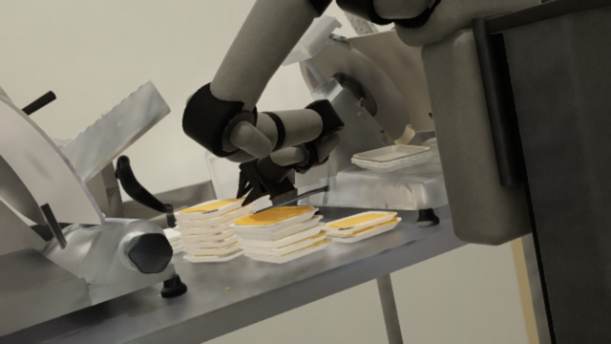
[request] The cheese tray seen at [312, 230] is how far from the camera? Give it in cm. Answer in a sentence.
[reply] The cheese tray seen at [312, 230] sits about 127.1 cm away.
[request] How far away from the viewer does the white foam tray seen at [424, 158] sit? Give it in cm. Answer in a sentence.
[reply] It's roughly 146.7 cm from the lens.
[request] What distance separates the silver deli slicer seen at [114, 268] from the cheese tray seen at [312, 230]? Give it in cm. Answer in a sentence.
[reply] My estimate is 35.5 cm.
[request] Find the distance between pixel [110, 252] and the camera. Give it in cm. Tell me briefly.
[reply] Depth: 110.5 cm.
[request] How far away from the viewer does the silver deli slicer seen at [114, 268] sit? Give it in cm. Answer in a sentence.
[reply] I'd say 110.7 cm.
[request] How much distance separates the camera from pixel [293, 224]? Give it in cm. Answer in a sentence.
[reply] The depth is 125.8 cm.
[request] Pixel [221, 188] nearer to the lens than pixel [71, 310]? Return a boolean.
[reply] False
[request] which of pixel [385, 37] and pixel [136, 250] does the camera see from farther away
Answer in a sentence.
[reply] Pixel [385, 37] is further away.
